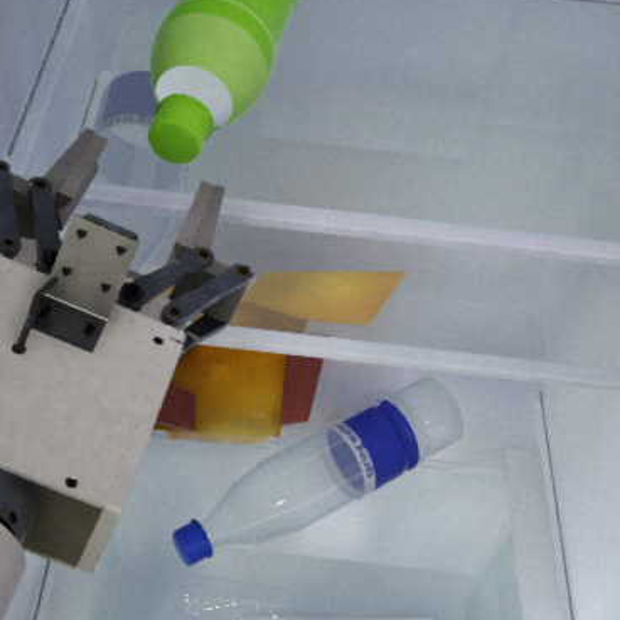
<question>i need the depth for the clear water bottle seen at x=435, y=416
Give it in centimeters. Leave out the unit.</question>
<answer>91.3</answer>
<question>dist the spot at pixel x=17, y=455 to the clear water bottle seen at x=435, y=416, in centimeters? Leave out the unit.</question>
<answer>62.7</answer>
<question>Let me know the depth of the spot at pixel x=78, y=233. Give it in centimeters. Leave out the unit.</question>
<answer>36.8</answer>
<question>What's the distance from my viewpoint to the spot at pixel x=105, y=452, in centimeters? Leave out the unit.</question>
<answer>34.0</answer>
